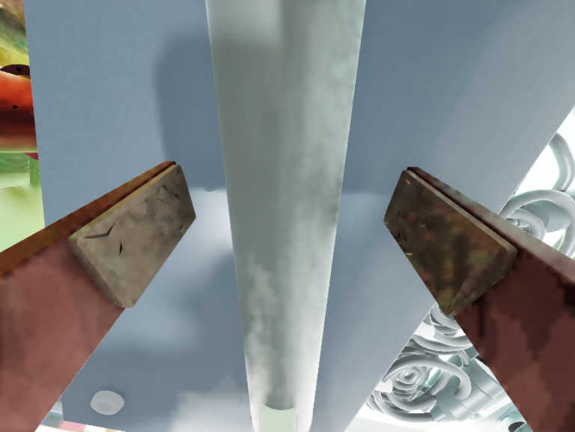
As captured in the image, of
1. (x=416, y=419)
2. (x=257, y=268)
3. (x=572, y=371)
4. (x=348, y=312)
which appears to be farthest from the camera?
(x=416, y=419)

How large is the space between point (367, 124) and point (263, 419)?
14.1 cm

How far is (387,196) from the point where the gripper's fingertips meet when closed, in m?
0.05

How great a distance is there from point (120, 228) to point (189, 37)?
0.258 feet

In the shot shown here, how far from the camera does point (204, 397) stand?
0.14 metres

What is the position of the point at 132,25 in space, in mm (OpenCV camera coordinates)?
(-59, -73, 73)

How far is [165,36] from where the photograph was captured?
74 millimetres

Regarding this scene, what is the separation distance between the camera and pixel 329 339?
12.4cm

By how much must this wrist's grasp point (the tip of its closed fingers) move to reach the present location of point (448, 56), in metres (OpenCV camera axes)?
(0.063, -0.055, 0.004)

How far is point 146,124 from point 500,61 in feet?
0.49

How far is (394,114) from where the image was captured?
8.2 centimetres

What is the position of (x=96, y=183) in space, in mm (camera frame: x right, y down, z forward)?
(-93, -16, 92)

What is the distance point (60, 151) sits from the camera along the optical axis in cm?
8.8

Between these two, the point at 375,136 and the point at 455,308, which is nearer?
the point at 455,308

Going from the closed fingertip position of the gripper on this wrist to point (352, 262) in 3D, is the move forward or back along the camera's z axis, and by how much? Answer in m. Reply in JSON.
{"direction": "forward", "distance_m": 0.034}

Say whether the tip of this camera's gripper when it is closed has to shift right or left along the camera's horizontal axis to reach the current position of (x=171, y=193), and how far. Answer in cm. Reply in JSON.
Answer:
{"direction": "left", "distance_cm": 3.8}

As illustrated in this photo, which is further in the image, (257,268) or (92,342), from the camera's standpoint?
(257,268)

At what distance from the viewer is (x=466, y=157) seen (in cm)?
8.8

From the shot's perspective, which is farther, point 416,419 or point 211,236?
point 416,419

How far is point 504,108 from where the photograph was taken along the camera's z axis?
3.19 inches

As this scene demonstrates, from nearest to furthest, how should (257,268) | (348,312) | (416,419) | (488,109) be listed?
(257,268), (488,109), (348,312), (416,419)

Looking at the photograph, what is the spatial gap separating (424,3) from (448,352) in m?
0.23

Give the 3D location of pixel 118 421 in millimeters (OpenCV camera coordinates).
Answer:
(-136, 164, 153)

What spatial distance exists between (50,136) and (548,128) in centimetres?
22.1

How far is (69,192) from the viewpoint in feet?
0.31

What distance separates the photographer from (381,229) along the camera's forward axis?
0.10 metres

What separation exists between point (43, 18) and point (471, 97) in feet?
0.56
